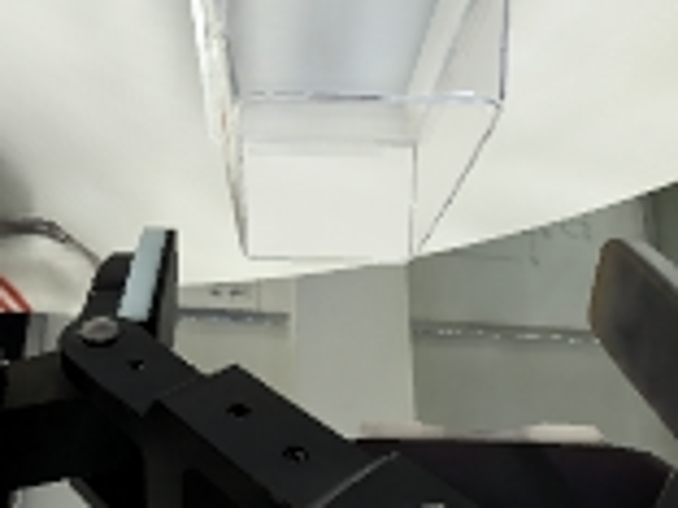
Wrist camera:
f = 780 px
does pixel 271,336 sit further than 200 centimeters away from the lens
No.

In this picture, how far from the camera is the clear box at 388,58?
20.3 centimeters.

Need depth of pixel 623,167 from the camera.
43.6 centimeters.

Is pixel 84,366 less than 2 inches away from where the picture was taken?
No.

